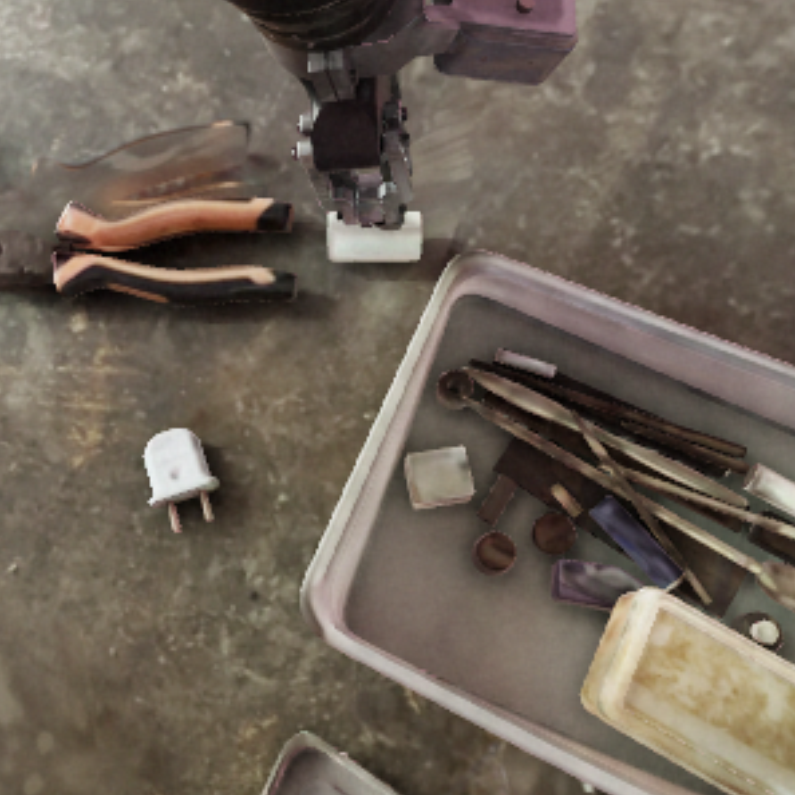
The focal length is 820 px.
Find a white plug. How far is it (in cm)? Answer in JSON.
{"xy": [169, 456], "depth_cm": 42.7}
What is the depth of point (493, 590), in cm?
40.4
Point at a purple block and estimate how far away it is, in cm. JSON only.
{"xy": [590, 584], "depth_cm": 38.5}
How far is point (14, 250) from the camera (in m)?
0.47
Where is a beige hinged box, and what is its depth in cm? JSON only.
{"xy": [761, 699], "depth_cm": 34.6}
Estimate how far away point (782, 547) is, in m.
0.39
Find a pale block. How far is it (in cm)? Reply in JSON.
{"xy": [451, 469], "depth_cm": 40.7}
